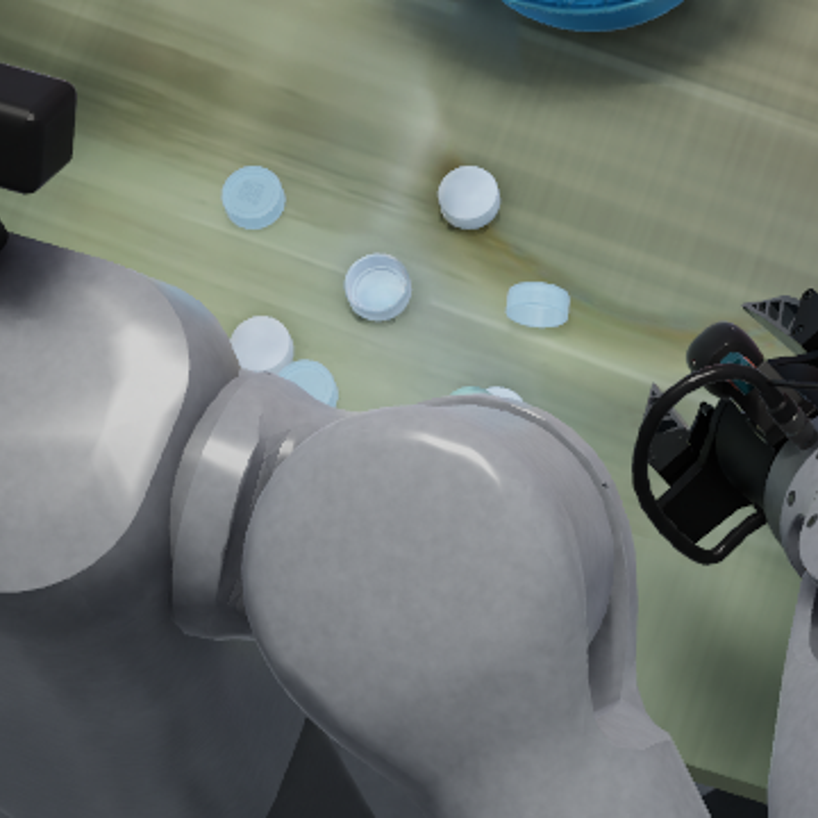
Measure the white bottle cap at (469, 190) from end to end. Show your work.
Real size ≈ 3.4 cm
Edges: (469, 166), (469, 229)
Apparent size = 229 - 166 = 63 px
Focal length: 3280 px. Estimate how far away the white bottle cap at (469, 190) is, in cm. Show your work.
Depth = focal length * real size / apparent size = 3280 * 3.4 / 63 = 177.0 cm
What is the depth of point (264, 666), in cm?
137.6
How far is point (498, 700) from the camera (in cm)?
108.6
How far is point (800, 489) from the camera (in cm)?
137.5
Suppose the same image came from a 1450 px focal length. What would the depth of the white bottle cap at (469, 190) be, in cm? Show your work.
Depth = focal length * real size / apparent size = 1450 * 3.4 / 63 = 78.3 cm
